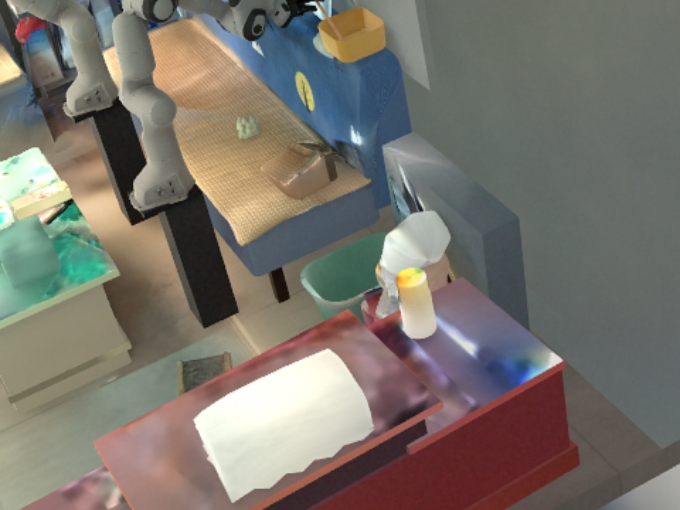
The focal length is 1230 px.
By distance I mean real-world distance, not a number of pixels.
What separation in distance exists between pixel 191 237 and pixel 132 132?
2.634 feet

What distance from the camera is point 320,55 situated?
4261 mm

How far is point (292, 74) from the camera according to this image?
4.540 m

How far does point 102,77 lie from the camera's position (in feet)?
15.111

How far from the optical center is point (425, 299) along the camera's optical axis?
341.1cm

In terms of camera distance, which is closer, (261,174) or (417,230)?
(417,230)

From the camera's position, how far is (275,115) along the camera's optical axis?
467.4 cm

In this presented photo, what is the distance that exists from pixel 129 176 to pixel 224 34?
745 millimetres

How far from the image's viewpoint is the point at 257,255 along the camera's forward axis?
4142 mm

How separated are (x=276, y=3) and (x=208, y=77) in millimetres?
1076

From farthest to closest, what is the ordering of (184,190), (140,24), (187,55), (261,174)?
(187,55), (261,174), (184,190), (140,24)

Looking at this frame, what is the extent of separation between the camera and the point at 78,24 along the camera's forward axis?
14.415 ft

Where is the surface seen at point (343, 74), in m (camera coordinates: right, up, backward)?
(0.012, 0.604, -4.122)

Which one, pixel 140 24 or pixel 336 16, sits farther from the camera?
pixel 336 16

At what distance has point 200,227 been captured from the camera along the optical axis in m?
4.137

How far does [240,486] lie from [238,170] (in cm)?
170.7

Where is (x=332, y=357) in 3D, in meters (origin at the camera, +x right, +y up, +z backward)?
(-0.020, -0.258, -3.093)

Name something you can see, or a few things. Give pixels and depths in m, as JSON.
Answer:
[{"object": "yellow container", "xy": [357, 21], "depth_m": 4.190}, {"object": "white sheet", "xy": [315, 421], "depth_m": 2.956}, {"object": "white plastic bag", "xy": [431, 238], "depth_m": 3.775}]
